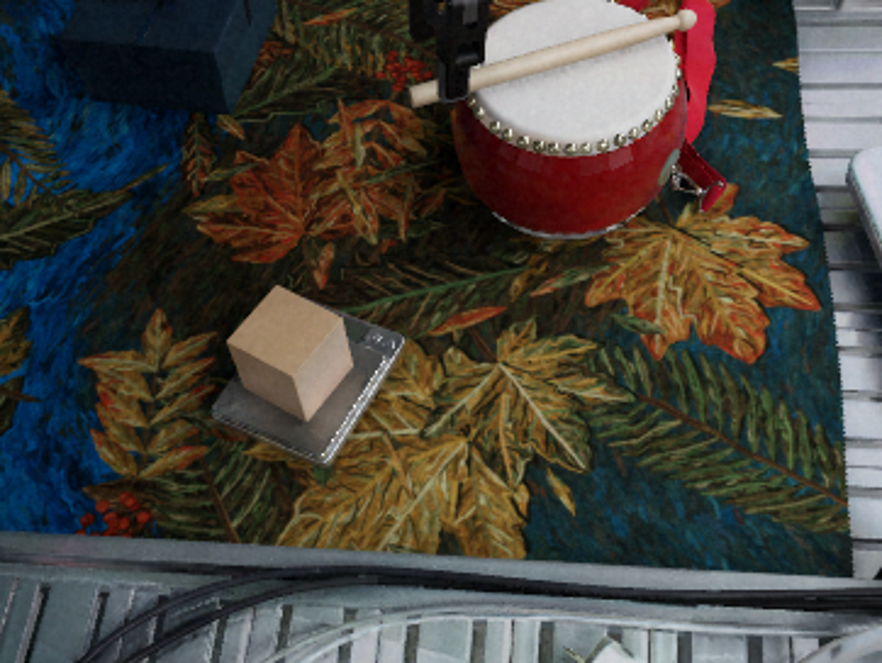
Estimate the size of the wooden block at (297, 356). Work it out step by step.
Real span: about 8.3 cm
Opposite edges: (248, 316), (335, 387)
Span in the image = sqrt((335 - 248)^2 + (387 - 316)^2) = 112 px
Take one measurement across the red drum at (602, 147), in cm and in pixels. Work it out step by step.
Real span: about 17.0 cm
Opposite edges: (470, 187), (686, 123)
Span in the image = sqrt((686 - 470)^2 + (187 - 123)^2) = 225 px
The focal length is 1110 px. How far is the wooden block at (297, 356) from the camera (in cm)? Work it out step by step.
Distance from the camera = focal length * real span / span in the image = 1110 * 8.3 / 112 = 82.3 cm
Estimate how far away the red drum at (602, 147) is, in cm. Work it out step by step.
Distance from the camera = focal length * real span / span in the image = 1110 * 17.0 / 225 = 83.9 cm
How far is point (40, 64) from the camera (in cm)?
106.6
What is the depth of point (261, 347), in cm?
78.5
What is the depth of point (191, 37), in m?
0.963
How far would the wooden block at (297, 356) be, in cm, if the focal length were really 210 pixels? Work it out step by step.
Distance from the camera = focal length * real span / span in the image = 210 * 8.3 / 112 = 15.6 cm
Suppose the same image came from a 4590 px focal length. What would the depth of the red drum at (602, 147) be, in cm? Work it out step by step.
Distance from the camera = focal length * real span / span in the image = 4590 * 17.0 / 225 = 346.8 cm
